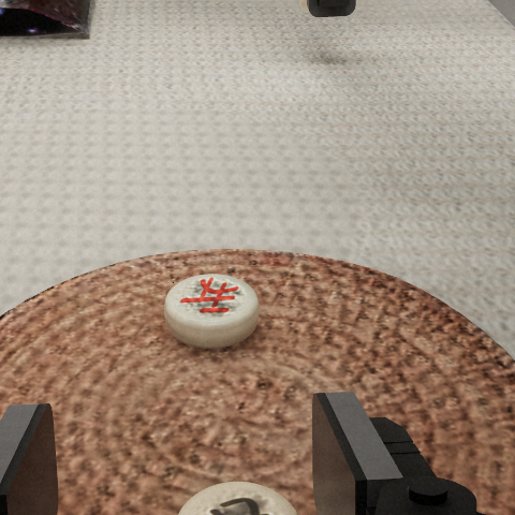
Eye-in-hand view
Is the spot at (354,388) left or right of the gripper, and by how much?
Options: right by 43 millimeters | left by 43 millimeters
right by 43 millimeters
Is my end effector aligned on the spot at (121,342) inside 29 millimeters?
Options: Yes | No
Yes
For alignment with the spot at (165,497), what lateral step should the arm take?
left by 4 millimeters
How far forward is the spot at (165,497), measured from the fingertips along where the gripper points?
Options: 52 millimeters | 36 millimeters | 25 millimeters | 74 millimeters
36 millimeters
